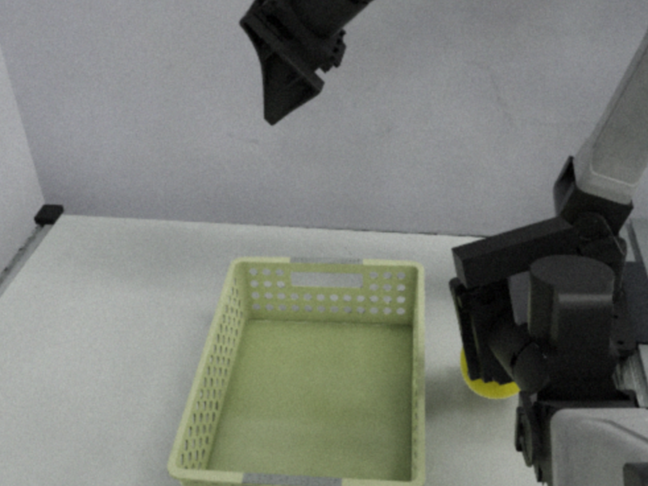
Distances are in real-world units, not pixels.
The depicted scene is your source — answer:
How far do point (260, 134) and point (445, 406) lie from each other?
1.437 ft

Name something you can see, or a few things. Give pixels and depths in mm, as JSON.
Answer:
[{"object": "light green plastic basket", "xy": [331, 407], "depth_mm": 811}]

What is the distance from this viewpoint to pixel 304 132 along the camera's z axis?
1.041m

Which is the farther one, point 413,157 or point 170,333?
point 413,157

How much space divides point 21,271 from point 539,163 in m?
0.672

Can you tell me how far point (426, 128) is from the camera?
101.3cm

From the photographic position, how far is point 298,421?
31.41 inches

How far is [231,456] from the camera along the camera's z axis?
2.517ft

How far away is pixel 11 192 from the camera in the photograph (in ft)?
3.525

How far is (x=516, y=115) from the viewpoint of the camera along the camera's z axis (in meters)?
0.985

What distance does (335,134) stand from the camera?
103.6 cm

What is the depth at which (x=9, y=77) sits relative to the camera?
1.053m

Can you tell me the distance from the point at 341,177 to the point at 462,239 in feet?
0.588

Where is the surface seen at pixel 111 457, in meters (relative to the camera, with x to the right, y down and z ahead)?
(-0.205, 0.206, 0.779)

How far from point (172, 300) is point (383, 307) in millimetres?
258

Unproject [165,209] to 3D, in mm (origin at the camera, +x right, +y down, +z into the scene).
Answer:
(-227, -48, 1148)

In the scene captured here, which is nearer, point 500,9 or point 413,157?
point 500,9

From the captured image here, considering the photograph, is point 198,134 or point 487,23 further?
point 198,134
